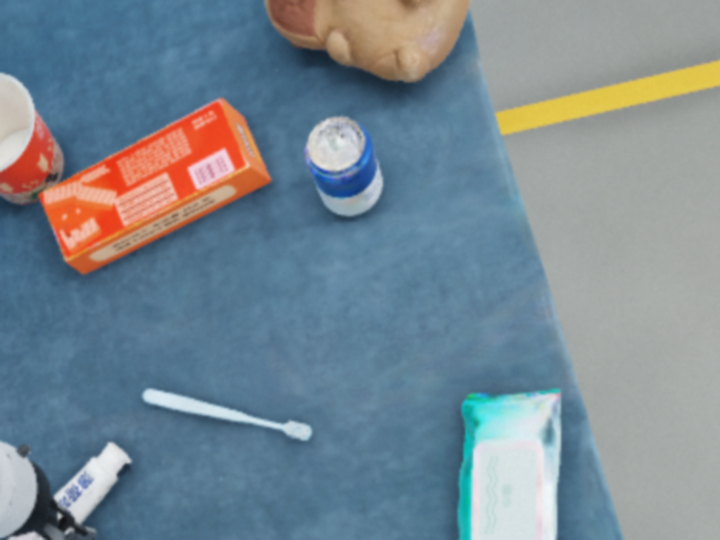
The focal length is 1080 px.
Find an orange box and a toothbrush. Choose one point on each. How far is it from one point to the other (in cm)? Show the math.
Orange box: pixel (182, 156), depth: about 112.9 cm
Toothbrush: pixel (202, 408), depth: about 112.1 cm
Difference across the image: about 26.5 cm
Depth difference = 112.9 - 112.1 = 0.8 cm
Distance = sqrt(difference across the image^2 + depth difference^2) = sqrt(26.5^2 + 0.8^2) = 26.5 cm
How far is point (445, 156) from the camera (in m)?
1.110
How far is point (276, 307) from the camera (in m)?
1.130
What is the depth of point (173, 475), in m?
1.127
